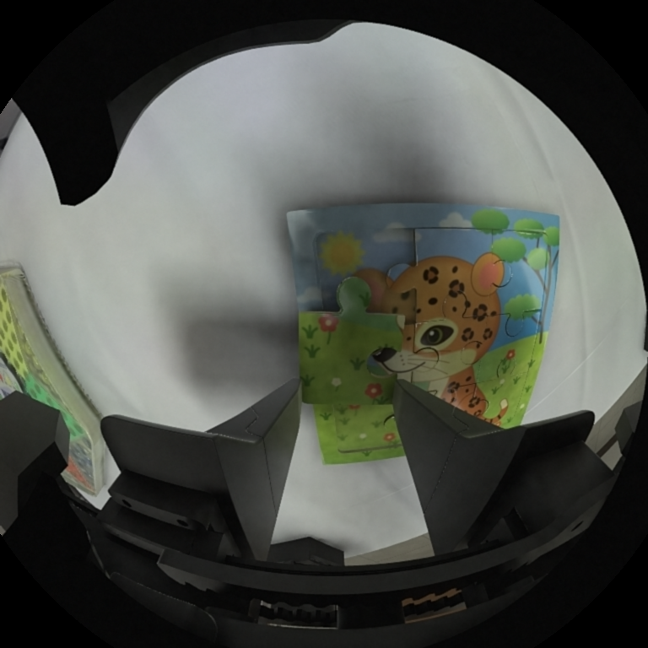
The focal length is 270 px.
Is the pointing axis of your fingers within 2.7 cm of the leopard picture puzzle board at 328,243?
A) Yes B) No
B)
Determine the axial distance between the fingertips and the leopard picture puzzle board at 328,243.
1.3 cm
